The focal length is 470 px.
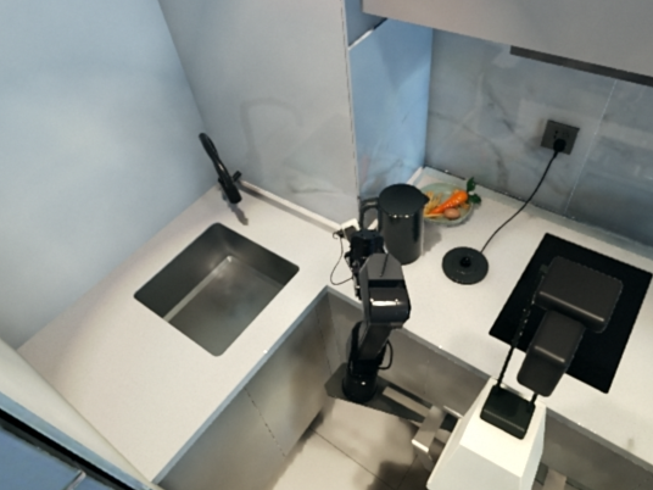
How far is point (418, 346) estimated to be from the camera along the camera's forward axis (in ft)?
4.600

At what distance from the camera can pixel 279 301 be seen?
142.7 centimetres

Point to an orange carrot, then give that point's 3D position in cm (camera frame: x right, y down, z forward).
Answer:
(459, 199), at (44.3, -15.1, 155.1)

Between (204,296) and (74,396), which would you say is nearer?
(74,396)

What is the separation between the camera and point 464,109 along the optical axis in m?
1.439

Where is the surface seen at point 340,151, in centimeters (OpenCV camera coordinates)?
(3.9, -25.5, 128.8)

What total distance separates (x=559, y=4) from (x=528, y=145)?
0.645 meters

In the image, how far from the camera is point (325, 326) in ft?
5.410

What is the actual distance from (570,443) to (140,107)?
5.034 feet

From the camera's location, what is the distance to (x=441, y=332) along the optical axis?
1299mm

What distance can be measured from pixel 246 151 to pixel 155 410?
2.753 feet

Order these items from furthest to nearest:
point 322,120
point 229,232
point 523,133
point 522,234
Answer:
point 229,232
point 522,234
point 523,133
point 322,120

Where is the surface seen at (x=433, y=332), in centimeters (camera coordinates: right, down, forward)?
(29.6, 24.2, 130.2)

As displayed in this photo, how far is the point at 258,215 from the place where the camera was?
1.677 metres

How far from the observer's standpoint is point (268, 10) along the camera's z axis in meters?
1.099

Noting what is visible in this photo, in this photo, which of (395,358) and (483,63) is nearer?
(483,63)

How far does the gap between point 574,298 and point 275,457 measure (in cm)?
139.2

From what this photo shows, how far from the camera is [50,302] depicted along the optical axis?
4.750 ft
